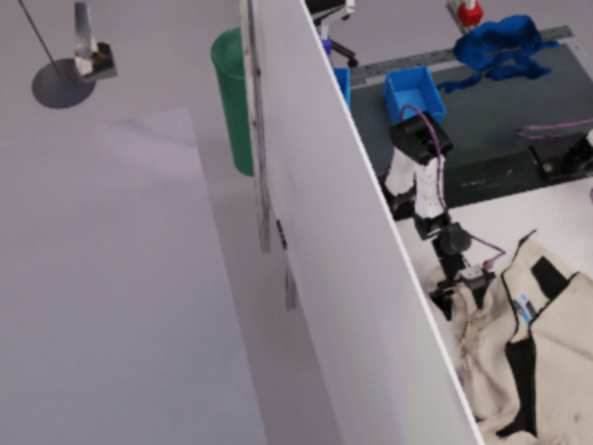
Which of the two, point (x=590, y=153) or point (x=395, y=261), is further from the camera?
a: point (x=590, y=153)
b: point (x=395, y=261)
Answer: a: point (x=590, y=153)
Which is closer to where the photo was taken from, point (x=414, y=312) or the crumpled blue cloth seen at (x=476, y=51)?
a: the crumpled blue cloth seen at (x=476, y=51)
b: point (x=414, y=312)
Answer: b: point (x=414, y=312)
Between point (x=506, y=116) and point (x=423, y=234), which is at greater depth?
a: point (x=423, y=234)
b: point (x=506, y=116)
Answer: b: point (x=506, y=116)
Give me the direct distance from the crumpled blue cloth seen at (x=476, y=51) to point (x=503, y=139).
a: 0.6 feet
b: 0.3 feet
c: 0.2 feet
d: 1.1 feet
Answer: d: 1.1 feet
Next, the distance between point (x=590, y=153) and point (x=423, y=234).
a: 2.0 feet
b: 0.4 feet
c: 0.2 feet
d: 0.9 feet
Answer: a: 2.0 feet
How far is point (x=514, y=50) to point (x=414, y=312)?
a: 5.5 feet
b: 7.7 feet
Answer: a: 5.5 feet
